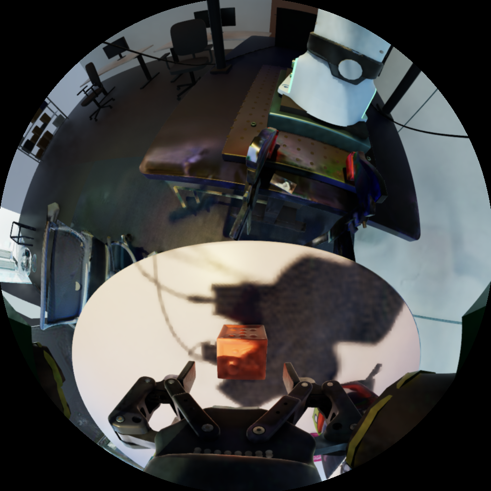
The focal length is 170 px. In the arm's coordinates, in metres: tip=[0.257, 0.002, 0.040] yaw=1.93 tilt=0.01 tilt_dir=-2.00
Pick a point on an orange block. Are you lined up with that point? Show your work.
Orange block: at (233, 349)
Going straight down, the gripper lands at: (239, 361)
Error right in the picture ~ -0.007 m
Error up in the picture ~ 0.015 m
Picture right, in the arm's axes = (cos(yaw), sin(yaw)) = (cos(1.93), sin(1.93)) = (-0.352, 0.936)
Picture up, in the arm's axes = (-sin(yaw), cos(yaw)) = (-0.936, -0.352)
Move = error right * picture right + error up * picture up = -0.007 * (-0.352, 0.936) + 0.015 * (-0.936, -0.352) = (-0.012, -0.012) m
Goal = tip + move = (0.257, 0.002) + (-0.012, -0.012) = (0.245, -0.010) m
Length of the move = sqrt((-0.012)**2 + (-0.012)**2) = 0.017 m
Lined up (within 0.02 m)? 0.017 < 0.02, so yes
